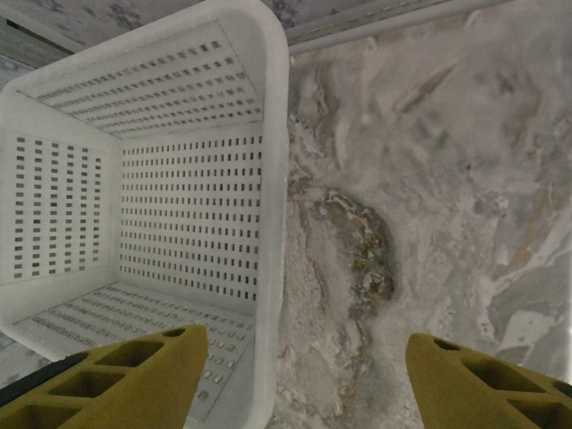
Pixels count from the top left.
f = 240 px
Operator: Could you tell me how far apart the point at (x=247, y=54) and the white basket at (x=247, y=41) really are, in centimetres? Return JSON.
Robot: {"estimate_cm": 1.2}
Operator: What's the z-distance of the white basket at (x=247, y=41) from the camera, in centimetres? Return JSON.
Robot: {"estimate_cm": 15.2}
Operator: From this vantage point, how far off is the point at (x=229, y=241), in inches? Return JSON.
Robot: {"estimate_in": 10.4}
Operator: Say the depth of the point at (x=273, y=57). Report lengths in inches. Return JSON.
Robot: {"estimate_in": 4.8}
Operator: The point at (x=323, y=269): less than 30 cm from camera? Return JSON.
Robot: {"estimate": true}
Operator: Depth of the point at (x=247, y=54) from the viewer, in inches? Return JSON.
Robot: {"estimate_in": 6.4}
